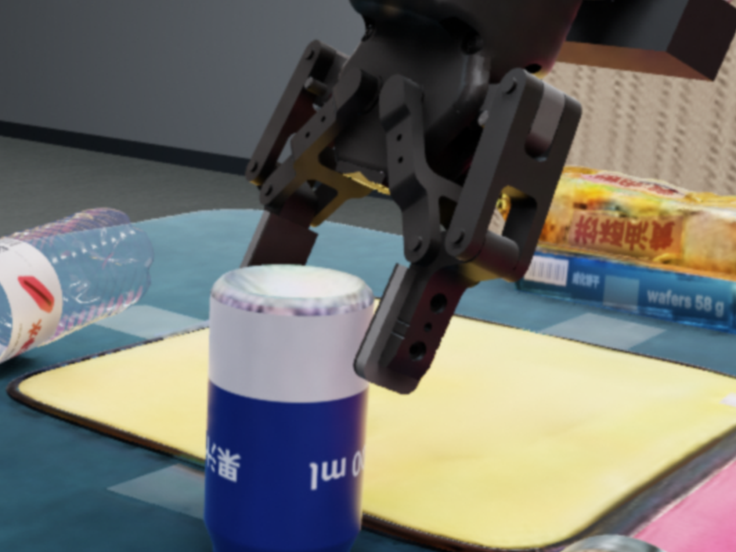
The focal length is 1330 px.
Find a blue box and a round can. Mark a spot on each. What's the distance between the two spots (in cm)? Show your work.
Blue box: at (555, 273), depth ~ 85.0 cm
Round can: at (292, 386), depth ~ 43.1 cm
Offset in the image plane ~ 19.3 cm
Depth offset = 85.0 - 43.1 = 41.9 cm
Straight-line distance = sqrt(offset in the image plane**2 + depth offset**2) = sqrt(19.3**2 + 41.9**2) = 46.1 cm
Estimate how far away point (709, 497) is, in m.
0.531
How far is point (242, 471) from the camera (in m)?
0.443
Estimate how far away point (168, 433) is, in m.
0.582
